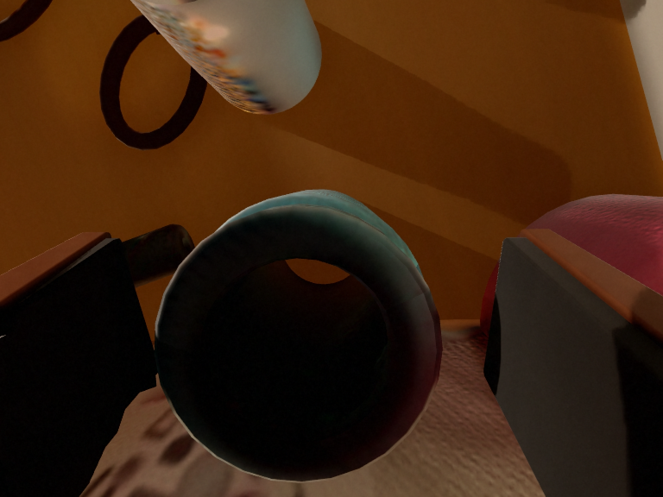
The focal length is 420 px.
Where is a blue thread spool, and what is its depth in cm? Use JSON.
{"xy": [339, 386], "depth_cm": 7.6}
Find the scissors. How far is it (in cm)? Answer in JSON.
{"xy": [107, 88], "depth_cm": 15.7}
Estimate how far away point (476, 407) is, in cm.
12.1
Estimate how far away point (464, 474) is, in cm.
9.7
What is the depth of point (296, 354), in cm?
9.4
